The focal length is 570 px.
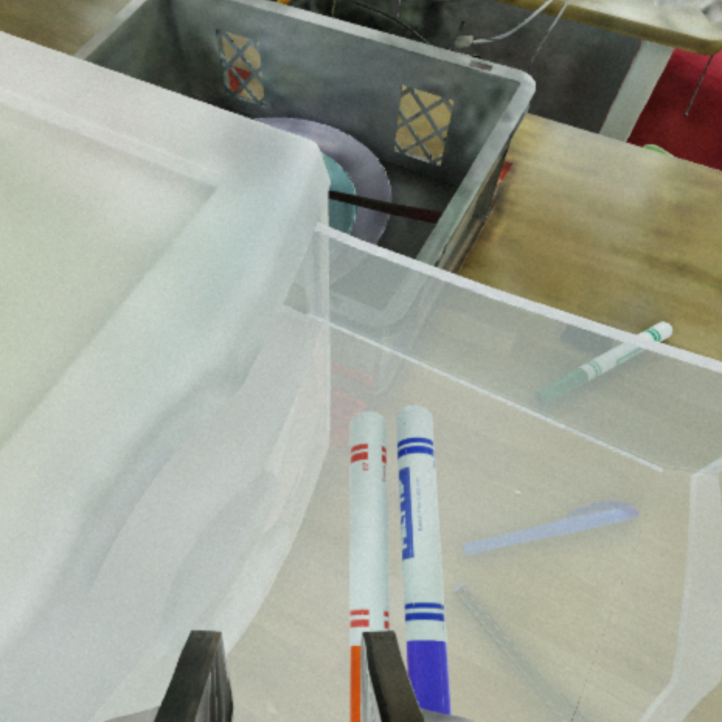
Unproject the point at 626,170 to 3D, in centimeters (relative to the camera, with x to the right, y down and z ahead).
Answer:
(26.8, -18.9, 66.9)

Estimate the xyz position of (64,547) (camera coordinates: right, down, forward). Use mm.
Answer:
(-78, 49, 136)

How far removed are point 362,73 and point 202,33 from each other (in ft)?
0.617

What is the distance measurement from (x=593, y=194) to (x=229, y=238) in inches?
21.52

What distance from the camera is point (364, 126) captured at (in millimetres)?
642

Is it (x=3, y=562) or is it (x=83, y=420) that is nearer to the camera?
(x=3, y=562)

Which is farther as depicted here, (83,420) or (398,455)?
(398,455)

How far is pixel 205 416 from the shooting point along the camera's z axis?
0.568 feet

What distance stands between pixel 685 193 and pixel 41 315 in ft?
2.141

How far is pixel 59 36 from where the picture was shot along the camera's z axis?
0.780 metres

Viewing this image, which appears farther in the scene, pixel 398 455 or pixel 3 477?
pixel 398 455

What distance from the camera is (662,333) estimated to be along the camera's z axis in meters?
0.541

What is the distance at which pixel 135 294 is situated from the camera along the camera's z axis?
179 millimetres

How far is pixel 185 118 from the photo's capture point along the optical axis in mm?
223

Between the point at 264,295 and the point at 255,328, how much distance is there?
1.1cm

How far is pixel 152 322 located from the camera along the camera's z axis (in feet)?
0.569

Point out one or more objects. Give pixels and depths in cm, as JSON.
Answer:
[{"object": "white marker", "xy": [367, 452], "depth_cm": 22.7}]

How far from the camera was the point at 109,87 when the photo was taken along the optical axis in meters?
0.231
